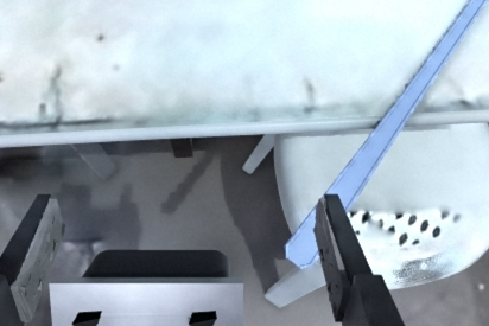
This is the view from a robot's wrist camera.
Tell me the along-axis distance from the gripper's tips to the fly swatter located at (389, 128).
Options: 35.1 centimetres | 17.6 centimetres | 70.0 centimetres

17.6 centimetres

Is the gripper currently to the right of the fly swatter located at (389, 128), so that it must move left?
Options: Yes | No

No

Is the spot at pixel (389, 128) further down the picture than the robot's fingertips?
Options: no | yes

no

